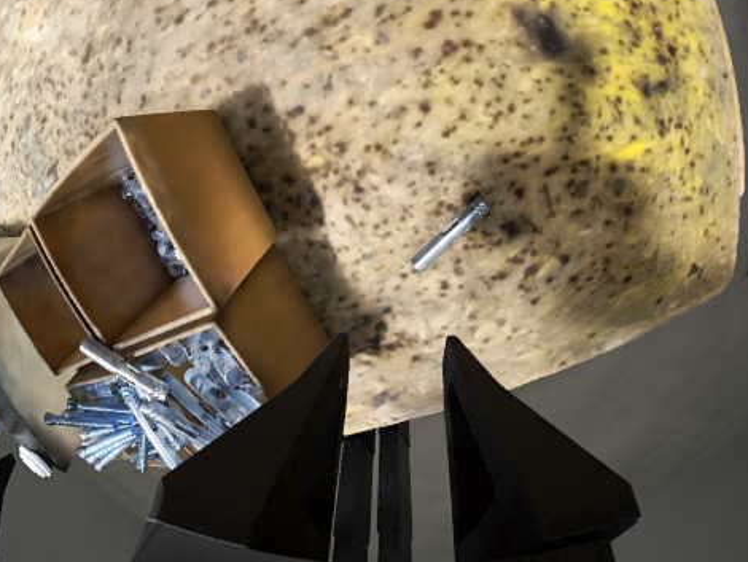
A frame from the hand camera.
**you're the gripper. is the brown nut box at (x=120, y=258) less than 290 mm from your fingertips? (Y/N)**
Y

**Looking at this frame, how far are the fingertips from the brown box at (x=64, y=328)?**
Approximately 331 mm.

**Tell me the gap between the fingertips and the surface at (x=24, y=234).**
Something like 255 mm.

**For alignment with the silver sleeve at (x=441, y=241), is a left correction of the hand required? (Y/N)**
N

**Estimate how much forward motion is left before the fingertips come level with the silver sleeve at (x=441, y=241).**
Around 141 mm to go.

**tool tip to the surface at (x=58, y=252), distance please**
The gap is 227 mm.

